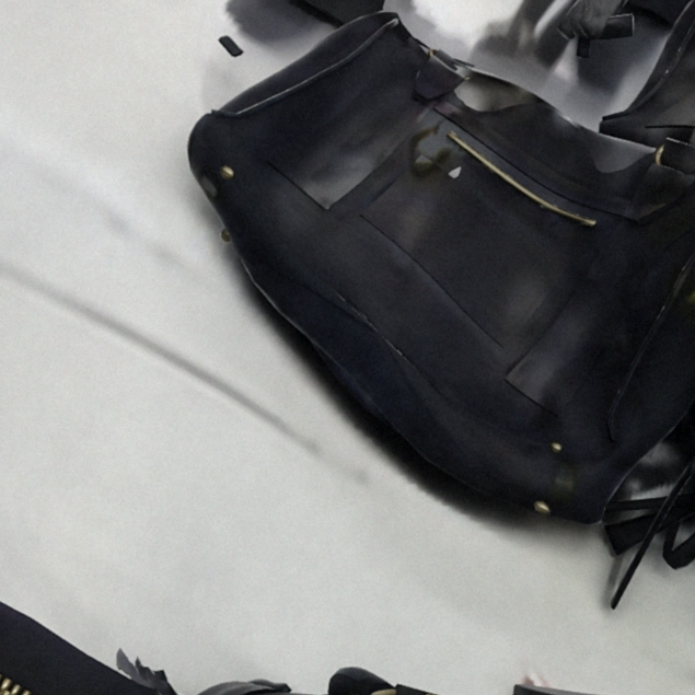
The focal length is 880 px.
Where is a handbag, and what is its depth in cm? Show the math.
Pixel: (428, 174)
Opposite edges: (273, 74), (690, 405)
Apparent size = sqrt((690 - 273)**2 + (405 - 74)**2) = 532 px
Real size ~ 30.0 cm
Distance = focal length * real size / apparent size = 880 * 30.0 / 532 = 49.6 cm
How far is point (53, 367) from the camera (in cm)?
48.1
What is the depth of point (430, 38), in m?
0.601
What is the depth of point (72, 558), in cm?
45.2
